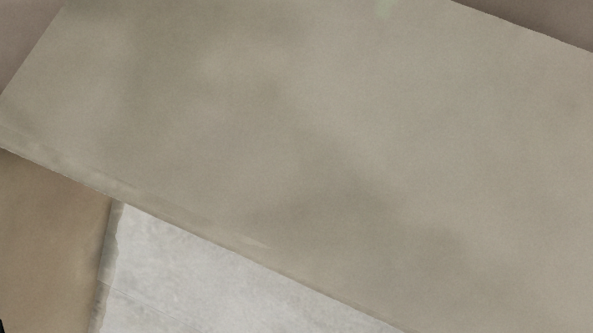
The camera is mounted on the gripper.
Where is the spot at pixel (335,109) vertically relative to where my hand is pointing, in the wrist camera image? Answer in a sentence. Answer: In the wrist camera image, the vertical offset of the spot at pixel (335,109) from the gripper's pointing line is 2.8 centimeters up.
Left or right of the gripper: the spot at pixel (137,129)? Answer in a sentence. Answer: To grasp the spot at pixel (137,129), the jaws have to slide left.
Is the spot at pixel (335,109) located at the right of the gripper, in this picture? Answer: yes
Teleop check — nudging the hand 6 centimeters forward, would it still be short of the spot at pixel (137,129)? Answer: yes
